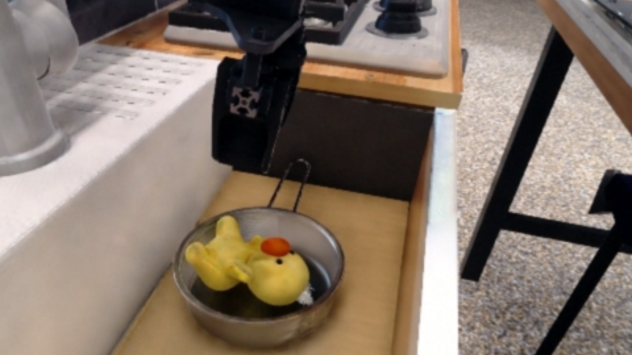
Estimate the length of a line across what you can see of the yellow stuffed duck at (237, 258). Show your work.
Physical size ~ 7.4 cm
Endpoints: (196, 241), (311, 290)
Size in the image = sqrt((311 - 196)**2 + (290 - 241)**2) = 125 px
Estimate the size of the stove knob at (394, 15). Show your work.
Physical size ~ 3.1 cm
Endpoints: (379, 15), (419, 17)
Size in the image = sqrt((419 - 379)**2 + (17 - 15)**2) = 40 px
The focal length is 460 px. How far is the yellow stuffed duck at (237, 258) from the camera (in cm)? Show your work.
Distance = focal length * physical size / size in the image = 460 * 7.4 / 125 = 27.2 cm
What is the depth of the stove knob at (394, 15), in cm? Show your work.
Distance = focal length * physical size / size in the image = 460 * 3.1 / 40 = 35.6 cm
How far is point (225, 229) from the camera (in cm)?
28.2
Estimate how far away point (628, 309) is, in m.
0.87
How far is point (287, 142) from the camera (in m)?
0.36
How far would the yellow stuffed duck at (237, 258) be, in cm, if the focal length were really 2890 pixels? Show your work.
Distance = focal length * physical size / size in the image = 2890 * 7.4 / 125 = 171.1 cm
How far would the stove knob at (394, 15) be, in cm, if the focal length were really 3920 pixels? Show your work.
Distance = focal length * physical size / size in the image = 3920 * 3.1 / 40 = 303.8 cm
